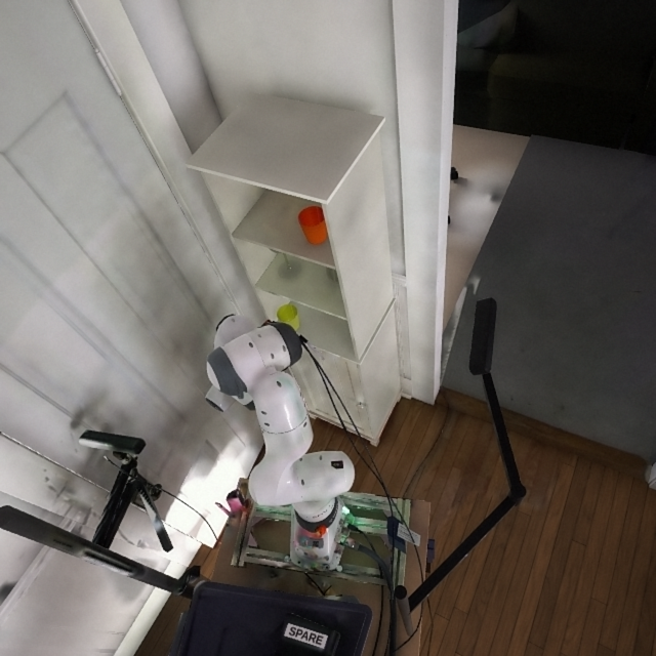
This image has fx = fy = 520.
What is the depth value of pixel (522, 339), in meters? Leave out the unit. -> 2.67
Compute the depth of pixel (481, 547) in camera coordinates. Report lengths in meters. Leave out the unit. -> 2.16
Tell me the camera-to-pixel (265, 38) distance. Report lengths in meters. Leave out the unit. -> 1.29
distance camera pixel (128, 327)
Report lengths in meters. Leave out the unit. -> 1.47
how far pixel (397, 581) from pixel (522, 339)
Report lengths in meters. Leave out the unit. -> 1.63
